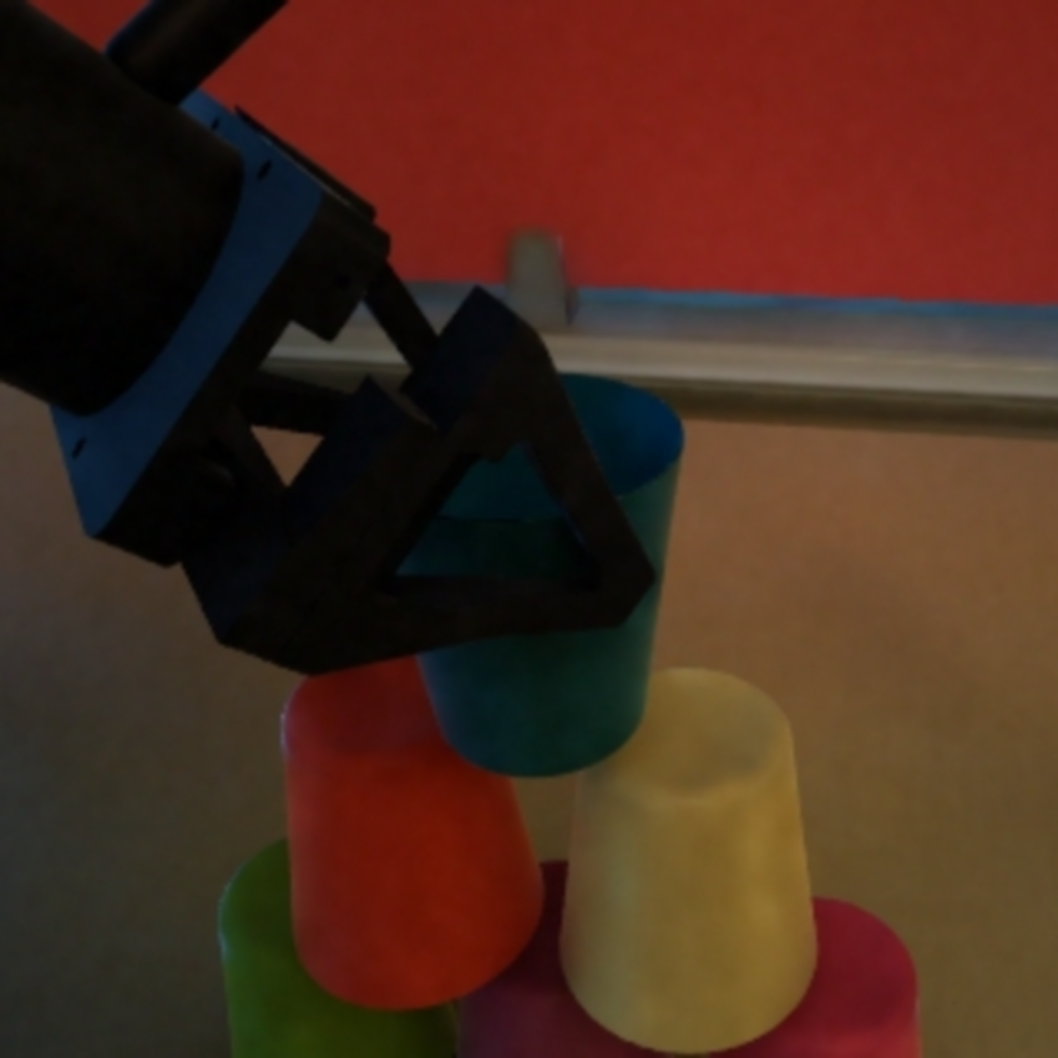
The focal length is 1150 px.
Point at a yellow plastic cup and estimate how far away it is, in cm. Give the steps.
Position in the image: (738, 943)
Edge pixels: (568, 861), (805, 861)
Size in the image = 805 - 568 = 237 px
Real size: about 6.4 cm
Depth = focal length * real size / size in the image = 1150 * 6.4 / 237 = 31.1 cm
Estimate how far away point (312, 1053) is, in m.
0.35
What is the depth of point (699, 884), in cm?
28.7
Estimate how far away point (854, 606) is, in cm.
63.1
